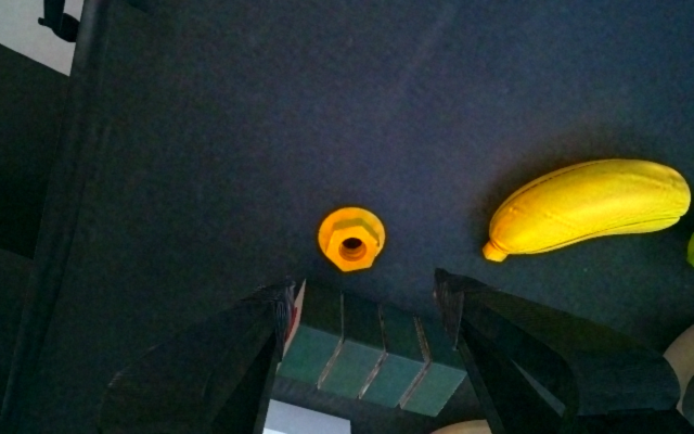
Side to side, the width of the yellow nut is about 32mm.
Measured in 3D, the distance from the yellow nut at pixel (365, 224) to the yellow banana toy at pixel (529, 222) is 73mm.
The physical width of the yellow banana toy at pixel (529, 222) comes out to 32mm.
